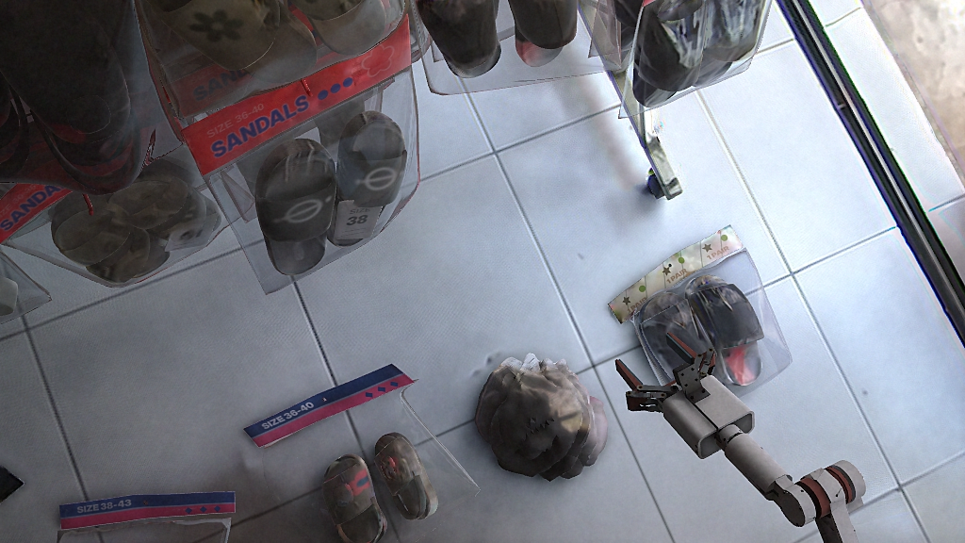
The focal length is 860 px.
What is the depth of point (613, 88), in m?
1.569
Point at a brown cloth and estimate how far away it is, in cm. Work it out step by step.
Pixel: (546, 411)
Edges: (495, 369), (582, 470)
Apparent size = sqrt((582 - 495)**2 + (470 - 369)**2) = 133 px
True size ~ 20.9 cm
Distance = focal length * true size / apparent size = 860 * 20.9 / 133 = 135.1 cm
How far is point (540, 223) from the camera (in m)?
1.492
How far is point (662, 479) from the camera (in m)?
1.423
